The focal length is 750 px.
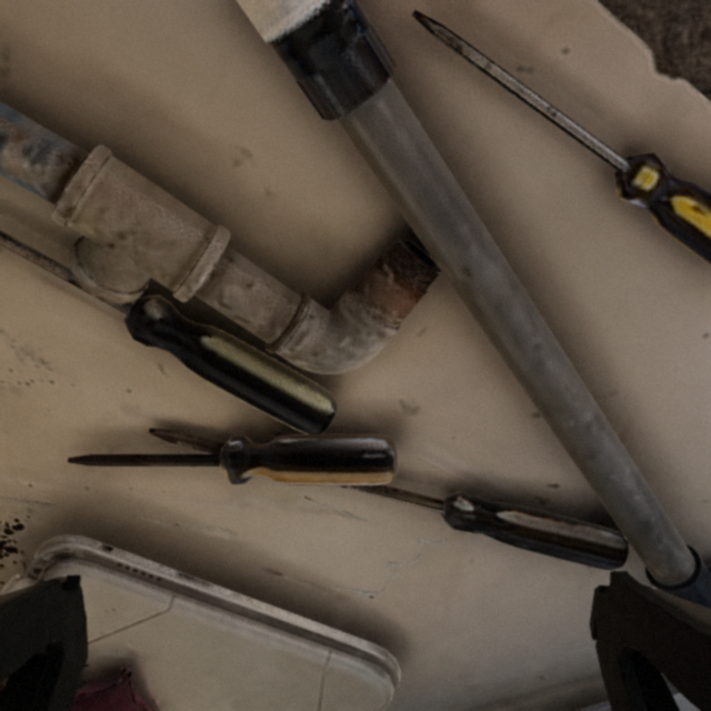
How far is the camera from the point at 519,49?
24.6cm

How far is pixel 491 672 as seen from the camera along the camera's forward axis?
452mm

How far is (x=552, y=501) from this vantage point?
0.366 meters

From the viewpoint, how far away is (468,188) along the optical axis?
274 mm

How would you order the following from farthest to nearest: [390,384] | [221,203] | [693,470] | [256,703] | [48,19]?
[256,703], [693,470], [390,384], [221,203], [48,19]

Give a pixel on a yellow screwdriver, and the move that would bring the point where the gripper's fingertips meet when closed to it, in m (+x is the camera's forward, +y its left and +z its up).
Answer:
(684, 202), offset (0.123, -0.115, 0.097)

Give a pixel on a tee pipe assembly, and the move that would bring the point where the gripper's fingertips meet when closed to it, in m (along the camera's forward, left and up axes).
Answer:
[147, 232], offset (0.122, 0.068, 0.086)

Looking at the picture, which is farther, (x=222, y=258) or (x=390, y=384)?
(x=390, y=384)

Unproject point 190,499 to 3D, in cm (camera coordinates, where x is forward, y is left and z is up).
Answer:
(37.4, 8.2, -7.2)

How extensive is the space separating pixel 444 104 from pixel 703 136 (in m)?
0.091

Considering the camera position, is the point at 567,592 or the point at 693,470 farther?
the point at 567,592

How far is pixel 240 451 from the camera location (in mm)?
332

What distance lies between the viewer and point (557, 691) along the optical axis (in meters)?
0.461

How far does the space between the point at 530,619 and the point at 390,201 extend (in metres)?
0.264

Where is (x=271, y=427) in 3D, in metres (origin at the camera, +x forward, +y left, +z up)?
(0.345, 0.039, -0.033)

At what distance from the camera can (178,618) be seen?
1.230ft

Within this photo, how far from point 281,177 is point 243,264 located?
0.035 metres

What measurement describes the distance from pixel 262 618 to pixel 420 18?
29.6 cm

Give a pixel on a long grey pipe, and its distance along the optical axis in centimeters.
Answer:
(339,88), 22.7 centimeters

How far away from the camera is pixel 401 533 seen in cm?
38.3
